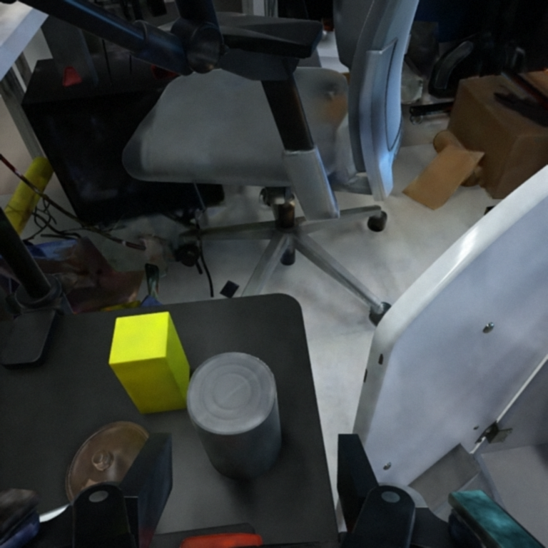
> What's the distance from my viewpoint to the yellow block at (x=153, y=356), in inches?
around 8.8 inches
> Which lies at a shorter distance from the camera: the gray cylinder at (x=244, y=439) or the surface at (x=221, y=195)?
the gray cylinder at (x=244, y=439)
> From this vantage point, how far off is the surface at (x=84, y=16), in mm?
around 252 millimeters
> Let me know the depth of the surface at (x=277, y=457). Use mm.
around 245 millimeters
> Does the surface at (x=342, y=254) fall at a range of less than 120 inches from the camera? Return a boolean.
true
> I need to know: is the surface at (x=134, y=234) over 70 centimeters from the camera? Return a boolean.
true
